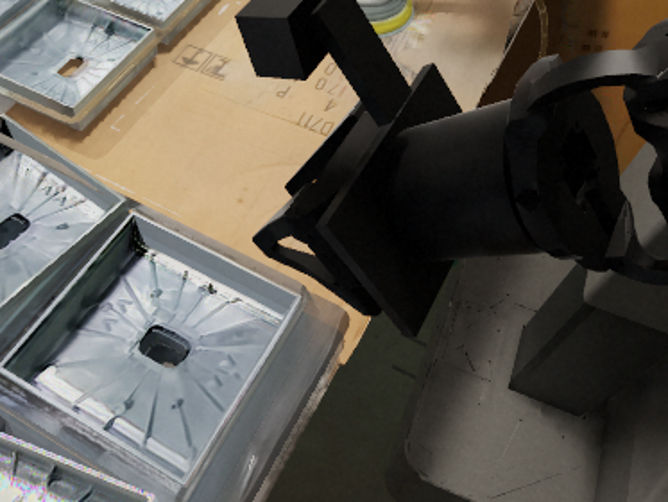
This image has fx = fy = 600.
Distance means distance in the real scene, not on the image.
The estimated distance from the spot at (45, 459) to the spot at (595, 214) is 30.4 centimeters.
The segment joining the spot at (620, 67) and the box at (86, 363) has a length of 33.1 centimeters.
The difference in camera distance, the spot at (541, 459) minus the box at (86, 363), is 54.9 centimeters.
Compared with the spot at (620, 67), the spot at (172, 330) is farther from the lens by 22.4 centimeters.
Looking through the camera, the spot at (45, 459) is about 32.6 centimeters away.
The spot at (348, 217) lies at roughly 22.6 centimeters from the camera.
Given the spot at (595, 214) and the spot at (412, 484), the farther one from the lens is the spot at (412, 484).
